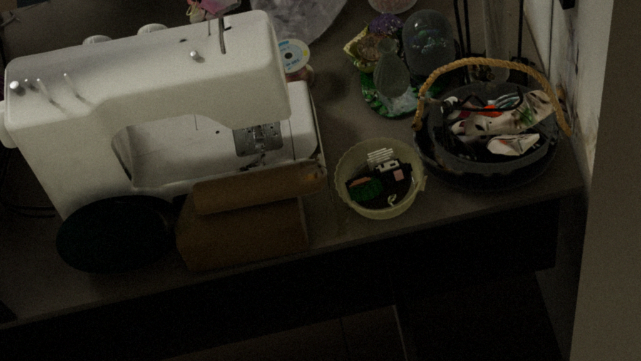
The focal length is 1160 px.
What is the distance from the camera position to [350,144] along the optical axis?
5.729 feet

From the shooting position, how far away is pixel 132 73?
150.9cm

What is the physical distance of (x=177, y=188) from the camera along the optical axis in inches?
65.52

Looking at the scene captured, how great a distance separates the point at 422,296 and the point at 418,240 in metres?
0.208

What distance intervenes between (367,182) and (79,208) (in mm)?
417

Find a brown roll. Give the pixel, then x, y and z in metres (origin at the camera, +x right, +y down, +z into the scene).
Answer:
(280,188), at (-0.054, 0.011, 1.588)

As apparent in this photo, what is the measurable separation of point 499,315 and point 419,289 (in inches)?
18.78

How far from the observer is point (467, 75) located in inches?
65.69

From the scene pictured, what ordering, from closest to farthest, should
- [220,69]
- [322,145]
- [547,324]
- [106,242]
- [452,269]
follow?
[220,69], [106,242], [322,145], [452,269], [547,324]

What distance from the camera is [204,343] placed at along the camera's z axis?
197.4 cm

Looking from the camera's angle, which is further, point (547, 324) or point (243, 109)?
point (547, 324)

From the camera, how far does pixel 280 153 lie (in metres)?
1.658

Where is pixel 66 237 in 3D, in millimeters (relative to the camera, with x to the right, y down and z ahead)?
(-353, 79, 1617)

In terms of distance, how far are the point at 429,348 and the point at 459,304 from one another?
11.4 cm

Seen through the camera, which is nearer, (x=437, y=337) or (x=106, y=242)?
(x=106, y=242)

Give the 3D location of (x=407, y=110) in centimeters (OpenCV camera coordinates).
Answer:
(13.2, -10.5, 175.2)

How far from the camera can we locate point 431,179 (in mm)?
1697

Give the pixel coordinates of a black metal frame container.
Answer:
(496, 40)

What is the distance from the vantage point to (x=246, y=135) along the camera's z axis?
1680 mm
